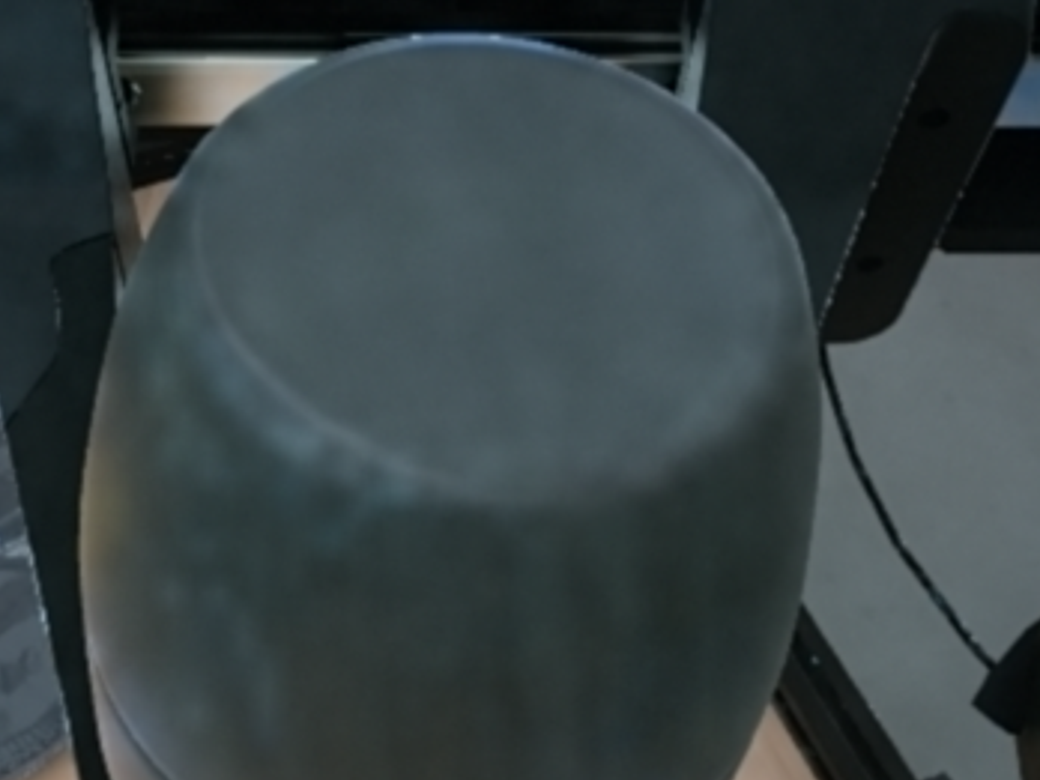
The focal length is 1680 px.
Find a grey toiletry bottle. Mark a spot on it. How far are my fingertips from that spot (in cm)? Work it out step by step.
Where the fingertips would meet: pixel (405, 623), depth: about 10.8 cm
Grey toiletry bottle: pixel (369, 494), depth: about 7.4 cm
Forward = object depth - fingertip depth = 7.4 - 10.8 = -3.4 cm
Right of the fingertips: about -0.2 cm
Down from the fingertips: about -1.0 cm
Distance = sqrt(forward^2 + right^2 + down^2) = sqrt((-3.4)^2 + (-0.2)^2 + (-1.0)^2) = 3.5 cm
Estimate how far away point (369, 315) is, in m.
0.078
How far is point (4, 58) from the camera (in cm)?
14.5
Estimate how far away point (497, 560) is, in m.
0.075
